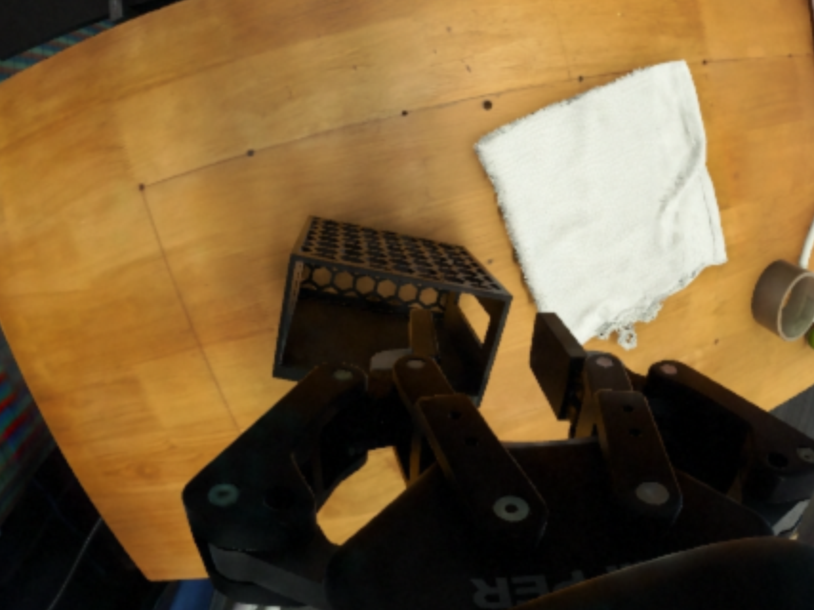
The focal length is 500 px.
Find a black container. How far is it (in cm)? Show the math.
Location: (311, 340)
Opposite edges: (284, 295), (501, 334)
Size in pixels = √((501 − 284)² + (334 − 295)²) = 220 px
True size ≈ 13.3 cm
Distance from the camera = focal length × true size ÷ size in pixels = 500 × 13.3 ÷ 220 = 30.2 cm
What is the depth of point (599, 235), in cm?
42.0
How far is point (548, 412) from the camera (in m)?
0.472
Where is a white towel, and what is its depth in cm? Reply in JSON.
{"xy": [578, 172], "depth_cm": 40.3}
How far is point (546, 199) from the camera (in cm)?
40.6
